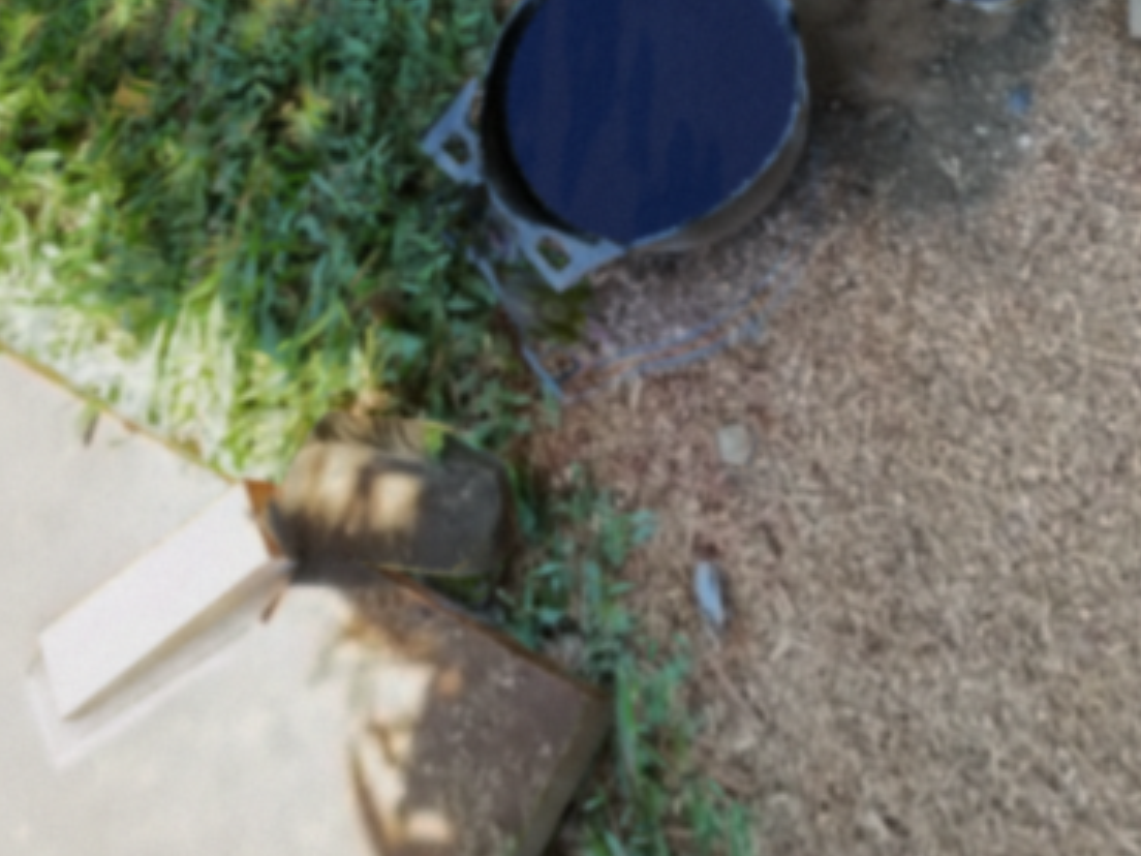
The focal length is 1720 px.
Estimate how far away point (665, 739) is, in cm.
114.8
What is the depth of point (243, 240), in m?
1.31
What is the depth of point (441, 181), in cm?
129.9
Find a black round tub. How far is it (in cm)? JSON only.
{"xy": [652, 107], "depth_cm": 121.7}
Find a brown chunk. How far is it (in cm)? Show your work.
Pixel: (348, 485)
Edge pixels: (283, 480), (517, 506)
Span in the image = sqrt((517 - 283)^2 + (506 - 480)^2) = 235 px
True span: about 16.3 cm
Depth = focal length * true span / span in the image = 1720 * 16.3 / 235 = 119.3 cm
